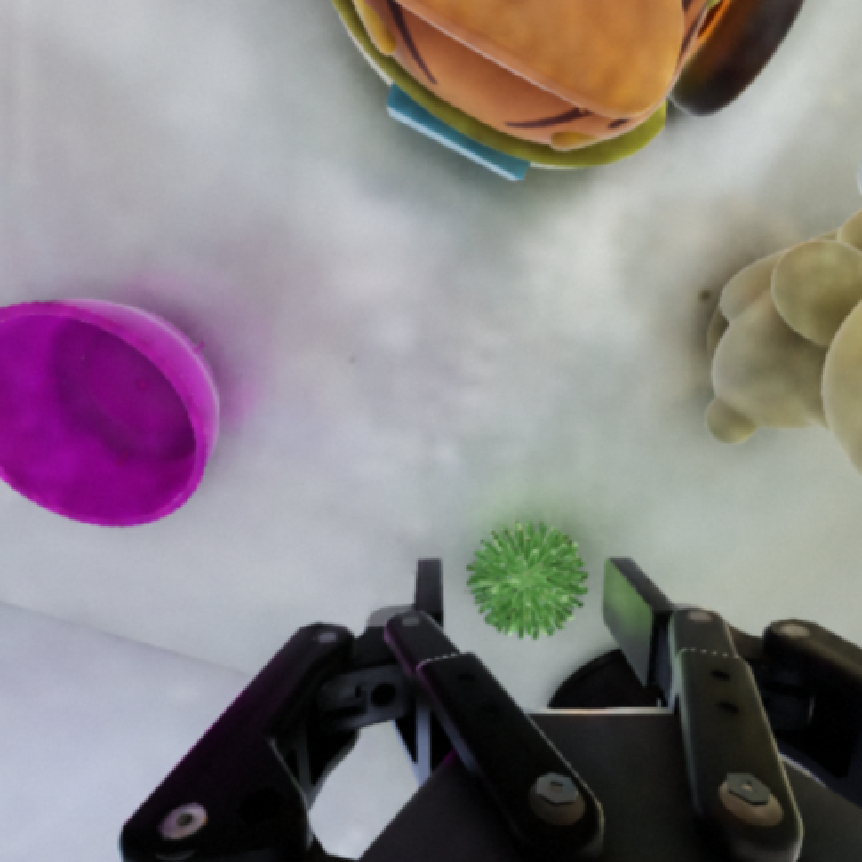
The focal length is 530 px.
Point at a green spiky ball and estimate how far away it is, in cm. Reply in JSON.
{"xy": [532, 571], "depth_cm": 16.7}
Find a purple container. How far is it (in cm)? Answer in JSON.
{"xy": [39, 402], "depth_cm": 15.2}
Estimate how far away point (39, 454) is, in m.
0.151
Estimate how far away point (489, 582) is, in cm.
17.0
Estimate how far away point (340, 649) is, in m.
0.111
